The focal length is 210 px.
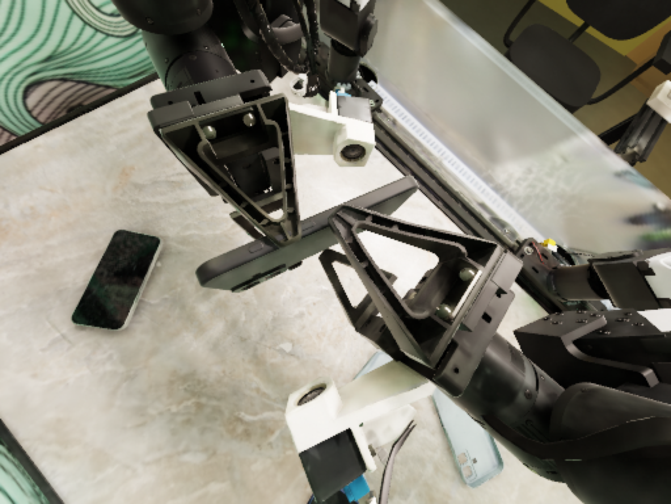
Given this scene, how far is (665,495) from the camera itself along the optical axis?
72 millimetres

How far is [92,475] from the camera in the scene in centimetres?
27.1

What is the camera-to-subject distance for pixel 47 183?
1.131 ft

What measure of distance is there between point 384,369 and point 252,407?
0.27m

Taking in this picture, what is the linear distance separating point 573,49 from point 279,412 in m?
2.07

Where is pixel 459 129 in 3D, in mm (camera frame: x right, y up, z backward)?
(293, 290, -498)

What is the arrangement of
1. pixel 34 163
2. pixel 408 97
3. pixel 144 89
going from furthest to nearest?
pixel 408 97
pixel 144 89
pixel 34 163

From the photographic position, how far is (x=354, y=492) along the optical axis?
11.9 centimetres

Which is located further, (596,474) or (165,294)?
(165,294)

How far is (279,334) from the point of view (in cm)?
34.1

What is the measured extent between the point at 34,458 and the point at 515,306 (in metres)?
0.77

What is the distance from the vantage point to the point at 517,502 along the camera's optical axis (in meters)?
0.33

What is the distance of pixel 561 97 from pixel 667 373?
1.51 m

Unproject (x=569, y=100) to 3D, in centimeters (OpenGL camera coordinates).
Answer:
(113.9, 73.7, -102.4)

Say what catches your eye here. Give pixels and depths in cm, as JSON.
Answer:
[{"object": "black phone case", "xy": [316, 231], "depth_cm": 12.0}]

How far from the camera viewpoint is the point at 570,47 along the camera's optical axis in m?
1.13

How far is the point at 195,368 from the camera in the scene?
1.030ft

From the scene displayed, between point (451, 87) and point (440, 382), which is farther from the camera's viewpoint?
point (451, 87)
